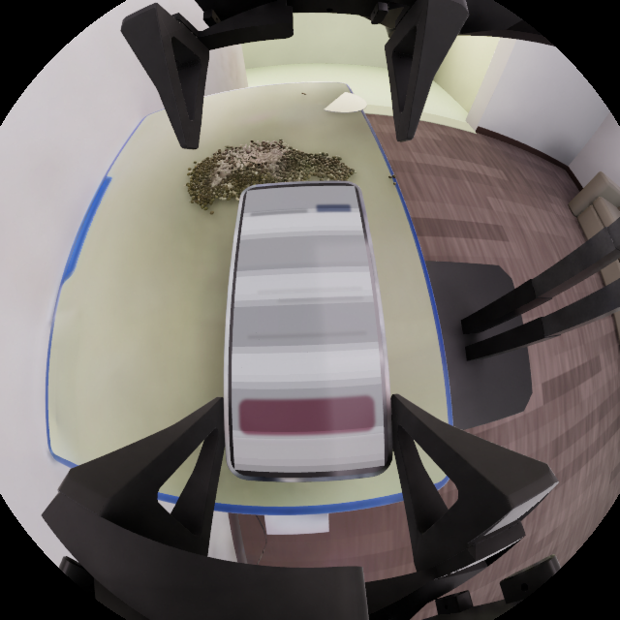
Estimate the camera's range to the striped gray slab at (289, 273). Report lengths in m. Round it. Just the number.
0.12

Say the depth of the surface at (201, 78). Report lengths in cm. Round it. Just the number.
8

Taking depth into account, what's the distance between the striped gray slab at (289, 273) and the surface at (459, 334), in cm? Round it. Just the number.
81

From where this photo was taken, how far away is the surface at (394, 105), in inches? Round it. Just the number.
4

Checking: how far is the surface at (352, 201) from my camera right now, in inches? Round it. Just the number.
5

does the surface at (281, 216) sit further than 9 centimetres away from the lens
yes

